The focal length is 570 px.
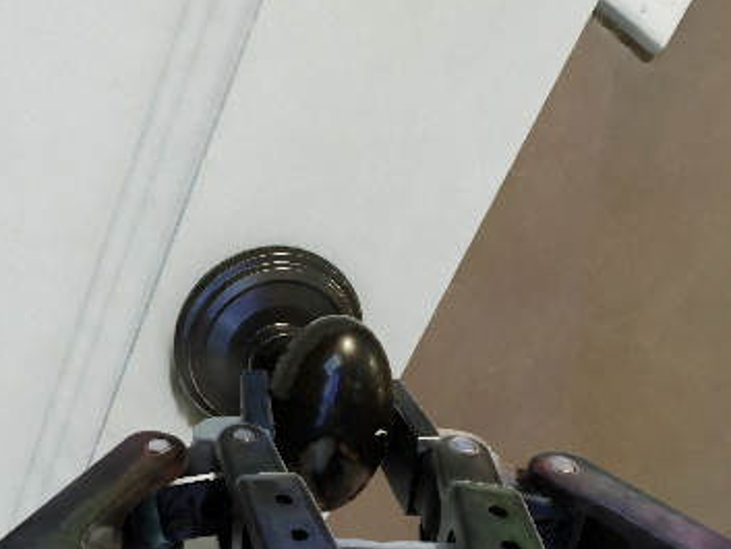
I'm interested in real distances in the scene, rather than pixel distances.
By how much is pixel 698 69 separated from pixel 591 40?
10.2cm

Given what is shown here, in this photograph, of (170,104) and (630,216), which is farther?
(630,216)

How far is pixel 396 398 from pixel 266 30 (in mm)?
112

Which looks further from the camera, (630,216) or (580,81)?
(630,216)

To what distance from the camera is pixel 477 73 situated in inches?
8.07

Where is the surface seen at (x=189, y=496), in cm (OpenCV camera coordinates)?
(-3.6, 4.5, 10.9)

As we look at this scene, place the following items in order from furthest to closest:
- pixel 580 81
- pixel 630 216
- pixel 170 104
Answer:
pixel 630 216, pixel 580 81, pixel 170 104

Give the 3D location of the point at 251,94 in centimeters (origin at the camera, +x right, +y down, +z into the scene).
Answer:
(-3.7, -5.4, 17.4)

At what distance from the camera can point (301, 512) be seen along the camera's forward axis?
0.292 ft

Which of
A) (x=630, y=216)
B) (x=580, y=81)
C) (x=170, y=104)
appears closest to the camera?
(x=170, y=104)

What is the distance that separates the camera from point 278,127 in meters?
0.181

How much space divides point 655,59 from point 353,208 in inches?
11.54

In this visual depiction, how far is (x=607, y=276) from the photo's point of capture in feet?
1.556

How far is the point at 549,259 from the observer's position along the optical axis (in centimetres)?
43.1

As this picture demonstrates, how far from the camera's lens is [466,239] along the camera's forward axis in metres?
0.222

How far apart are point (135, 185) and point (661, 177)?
39.3cm

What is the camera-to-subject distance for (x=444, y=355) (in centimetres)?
40.8

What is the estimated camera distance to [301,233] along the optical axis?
0.194 m

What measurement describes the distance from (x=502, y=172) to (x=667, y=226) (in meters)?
0.316

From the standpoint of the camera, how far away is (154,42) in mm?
167

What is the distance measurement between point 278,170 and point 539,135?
0.238 meters

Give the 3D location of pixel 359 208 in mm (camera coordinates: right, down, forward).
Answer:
(-5, -22, 201)
